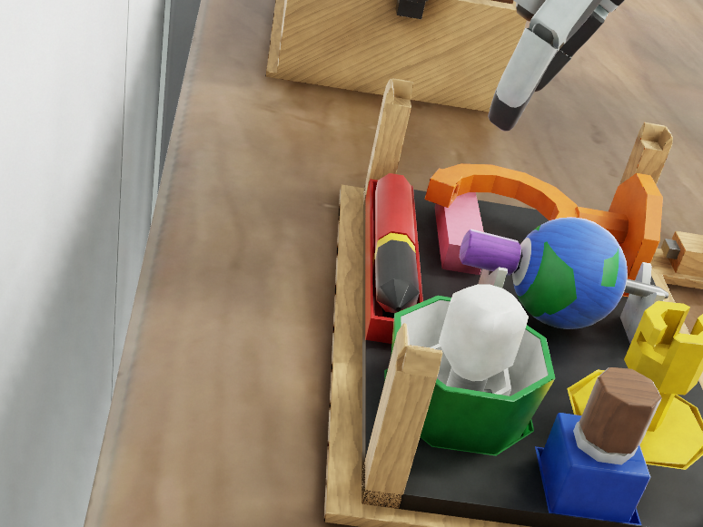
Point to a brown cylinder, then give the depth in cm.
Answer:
[612, 393], 31.4 cm

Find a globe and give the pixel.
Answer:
(566, 251)

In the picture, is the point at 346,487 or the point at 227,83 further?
the point at 227,83

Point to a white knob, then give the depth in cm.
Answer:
(476, 345), 33.9 cm

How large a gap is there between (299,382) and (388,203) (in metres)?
0.106

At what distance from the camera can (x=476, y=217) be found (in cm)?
47.2

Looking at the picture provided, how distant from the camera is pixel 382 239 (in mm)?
426

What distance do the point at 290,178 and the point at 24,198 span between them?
13.8 centimetres

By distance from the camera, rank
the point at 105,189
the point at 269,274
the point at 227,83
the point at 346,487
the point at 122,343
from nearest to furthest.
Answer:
1. the point at 346,487
2. the point at 269,274
3. the point at 227,83
4. the point at 105,189
5. the point at 122,343

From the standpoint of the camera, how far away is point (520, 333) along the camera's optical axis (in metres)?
0.342

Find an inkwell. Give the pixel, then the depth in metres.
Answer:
(570,469), 0.322 metres

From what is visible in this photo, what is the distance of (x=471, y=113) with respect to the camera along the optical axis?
65.4 cm

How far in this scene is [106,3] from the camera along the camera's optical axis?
1.997ft

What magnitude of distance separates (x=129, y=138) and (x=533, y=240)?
0.469 m

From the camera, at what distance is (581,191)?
582 mm

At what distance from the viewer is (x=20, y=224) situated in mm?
474

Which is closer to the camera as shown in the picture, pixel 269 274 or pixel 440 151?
pixel 269 274

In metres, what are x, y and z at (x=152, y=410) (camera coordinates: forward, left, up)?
(0.358, 0.073, -0.054)

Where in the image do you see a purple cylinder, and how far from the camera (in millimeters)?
[473,242], 404 millimeters

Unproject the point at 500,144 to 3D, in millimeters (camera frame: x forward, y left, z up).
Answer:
(620, -94, 75)

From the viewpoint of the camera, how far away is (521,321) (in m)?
0.342

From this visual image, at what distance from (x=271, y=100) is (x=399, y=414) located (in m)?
0.349
